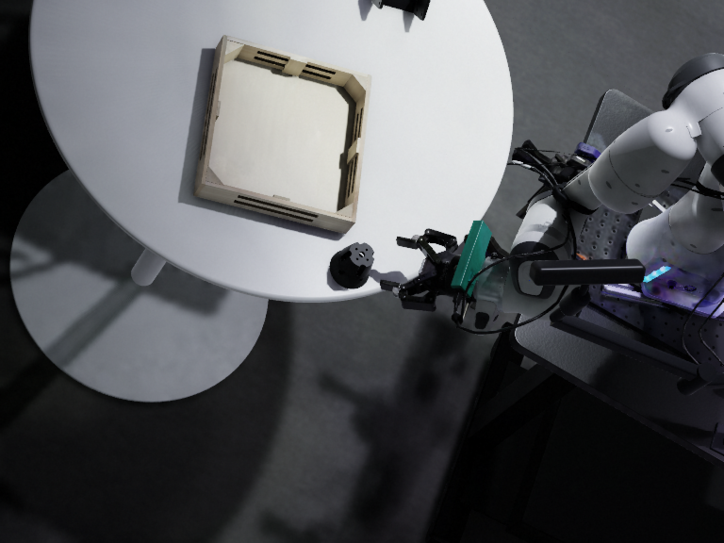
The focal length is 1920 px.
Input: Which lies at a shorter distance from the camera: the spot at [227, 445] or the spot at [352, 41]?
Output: The spot at [352, 41]
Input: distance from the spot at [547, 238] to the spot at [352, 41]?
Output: About 64 centimeters
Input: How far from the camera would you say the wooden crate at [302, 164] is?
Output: About 340 centimeters
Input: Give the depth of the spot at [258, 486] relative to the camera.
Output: About 430 centimeters
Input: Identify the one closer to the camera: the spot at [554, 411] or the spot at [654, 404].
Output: The spot at [654, 404]
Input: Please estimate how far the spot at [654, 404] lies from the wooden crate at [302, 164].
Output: About 77 centimeters
